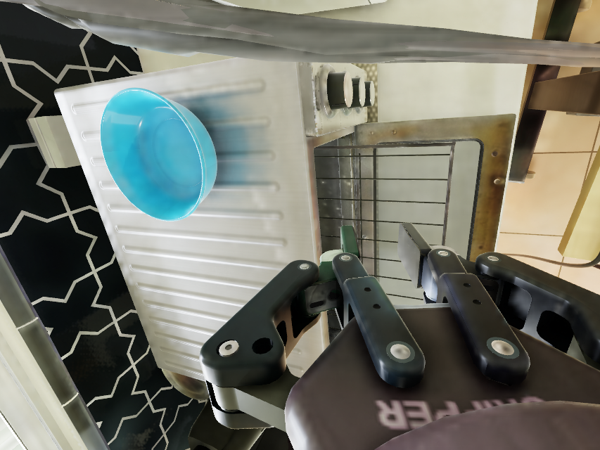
| the blue bowl @ 157,170 grasp width | 11.7 cm |
| measured depth of the blue bowl @ 157,170 | 30.0 cm |
